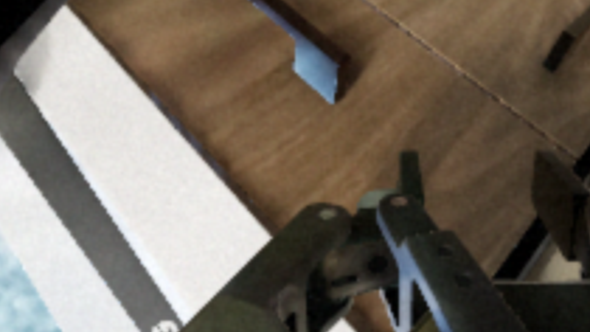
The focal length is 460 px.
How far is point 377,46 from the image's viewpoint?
28.8 cm

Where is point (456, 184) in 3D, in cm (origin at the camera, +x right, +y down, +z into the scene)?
(8.9, 0.9, 23.6)

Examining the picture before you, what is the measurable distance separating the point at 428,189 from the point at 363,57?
0.097m

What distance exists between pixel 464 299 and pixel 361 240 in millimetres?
41

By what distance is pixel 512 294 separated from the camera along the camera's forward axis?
8.9 cm

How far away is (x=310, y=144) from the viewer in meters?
0.249

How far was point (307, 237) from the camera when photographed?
0.111 m

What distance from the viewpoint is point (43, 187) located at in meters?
0.255

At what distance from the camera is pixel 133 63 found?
0.276 metres

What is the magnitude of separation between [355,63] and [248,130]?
0.260 feet

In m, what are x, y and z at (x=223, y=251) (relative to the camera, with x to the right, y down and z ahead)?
(-0.023, 0.032, 0.208)

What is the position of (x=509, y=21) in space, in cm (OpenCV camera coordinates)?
(16.4, -10.7, 30.6)

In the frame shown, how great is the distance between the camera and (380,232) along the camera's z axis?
0.393 feet

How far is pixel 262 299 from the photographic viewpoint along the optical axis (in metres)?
0.094

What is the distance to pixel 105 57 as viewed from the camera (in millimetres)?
262
